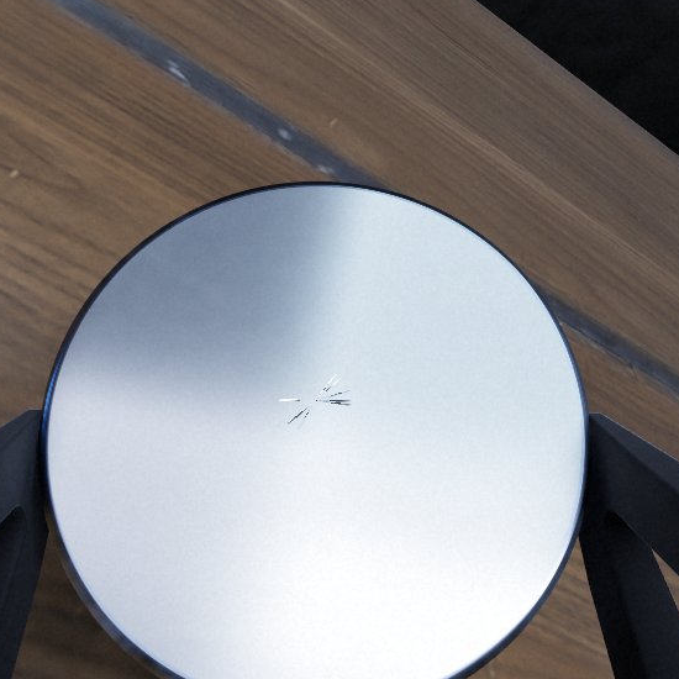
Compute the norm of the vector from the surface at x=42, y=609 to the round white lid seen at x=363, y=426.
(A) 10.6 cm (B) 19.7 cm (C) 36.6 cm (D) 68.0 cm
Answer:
(A) 10.6 cm
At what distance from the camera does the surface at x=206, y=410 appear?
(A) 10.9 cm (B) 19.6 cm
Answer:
(A) 10.9 cm
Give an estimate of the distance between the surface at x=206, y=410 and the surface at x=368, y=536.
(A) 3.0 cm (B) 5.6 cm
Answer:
(A) 3.0 cm
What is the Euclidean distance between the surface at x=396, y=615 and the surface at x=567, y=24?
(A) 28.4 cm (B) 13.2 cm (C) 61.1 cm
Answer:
(C) 61.1 cm
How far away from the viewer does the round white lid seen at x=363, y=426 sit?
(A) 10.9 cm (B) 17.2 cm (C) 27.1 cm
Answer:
(A) 10.9 cm
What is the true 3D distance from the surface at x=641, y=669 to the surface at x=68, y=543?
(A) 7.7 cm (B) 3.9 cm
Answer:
(A) 7.7 cm
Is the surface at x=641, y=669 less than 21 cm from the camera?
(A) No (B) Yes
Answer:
(B) Yes
